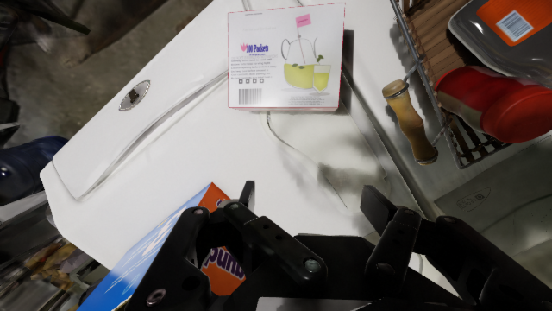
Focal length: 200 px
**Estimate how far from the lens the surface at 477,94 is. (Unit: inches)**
Approximately 9.7 in.

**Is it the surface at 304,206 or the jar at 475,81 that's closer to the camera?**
The jar at 475,81.

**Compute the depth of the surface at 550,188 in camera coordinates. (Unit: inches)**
Approximately 13.1 in.

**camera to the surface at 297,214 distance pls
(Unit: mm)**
Approximately 424 mm.

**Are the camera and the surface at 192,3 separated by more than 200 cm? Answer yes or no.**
No.

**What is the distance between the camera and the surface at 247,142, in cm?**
Approximately 36.9 cm.

